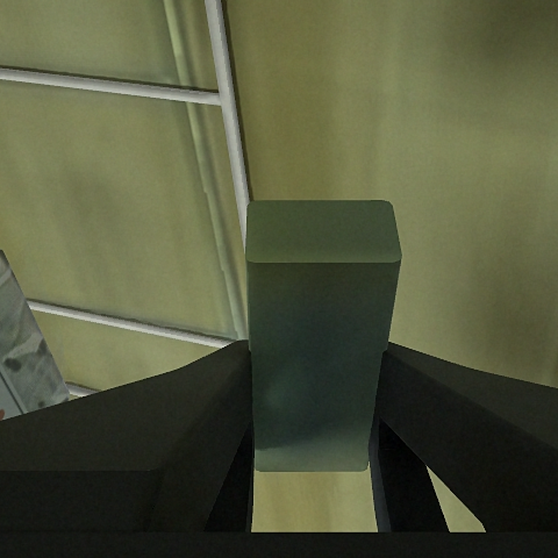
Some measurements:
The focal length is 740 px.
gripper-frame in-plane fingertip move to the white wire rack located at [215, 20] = 2.2 cm to the left, then 4.8 cm up
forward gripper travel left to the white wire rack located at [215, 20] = 10.9 cm
